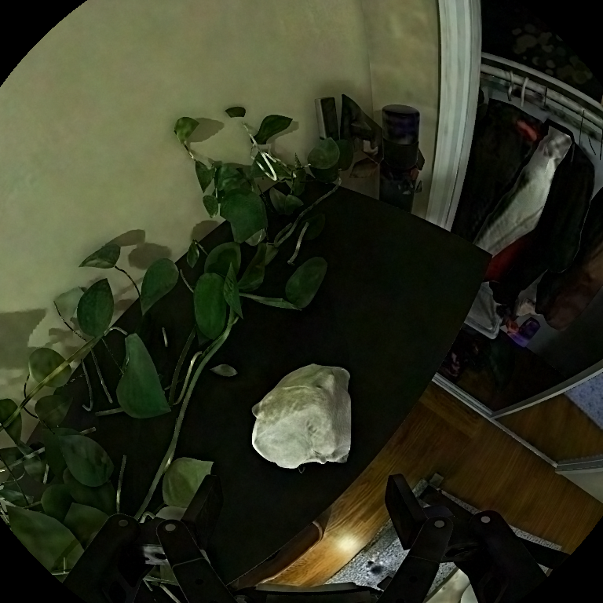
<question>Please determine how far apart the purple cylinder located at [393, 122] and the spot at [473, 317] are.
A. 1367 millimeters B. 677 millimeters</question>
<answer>A.</answer>
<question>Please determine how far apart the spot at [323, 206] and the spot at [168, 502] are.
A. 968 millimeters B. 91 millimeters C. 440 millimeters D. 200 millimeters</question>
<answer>C.</answer>
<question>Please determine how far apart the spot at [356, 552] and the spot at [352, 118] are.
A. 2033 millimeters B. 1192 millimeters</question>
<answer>A.</answer>
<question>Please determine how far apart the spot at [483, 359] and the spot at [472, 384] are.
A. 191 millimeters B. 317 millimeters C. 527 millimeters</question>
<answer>A.</answer>
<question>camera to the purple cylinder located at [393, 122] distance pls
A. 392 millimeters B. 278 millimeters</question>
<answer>A.</answer>
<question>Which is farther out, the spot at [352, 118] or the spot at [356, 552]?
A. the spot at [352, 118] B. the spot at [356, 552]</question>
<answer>B.</answer>
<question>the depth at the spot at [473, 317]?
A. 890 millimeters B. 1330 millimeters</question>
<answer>B.</answer>
